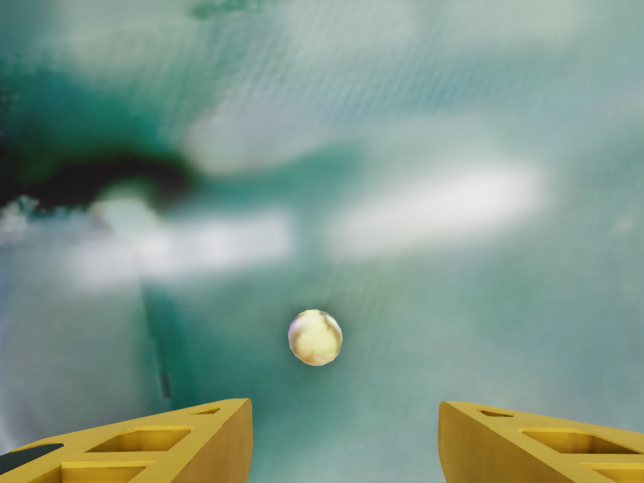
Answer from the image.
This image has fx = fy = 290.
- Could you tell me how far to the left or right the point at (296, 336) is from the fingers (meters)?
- Left 0.015 meters.
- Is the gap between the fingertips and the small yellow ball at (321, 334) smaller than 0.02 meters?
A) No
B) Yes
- A
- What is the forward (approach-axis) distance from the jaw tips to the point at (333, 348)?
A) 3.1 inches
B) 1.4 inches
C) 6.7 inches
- B
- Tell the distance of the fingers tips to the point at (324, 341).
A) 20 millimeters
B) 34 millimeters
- B
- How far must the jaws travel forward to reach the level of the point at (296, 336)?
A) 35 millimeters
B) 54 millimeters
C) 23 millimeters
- A
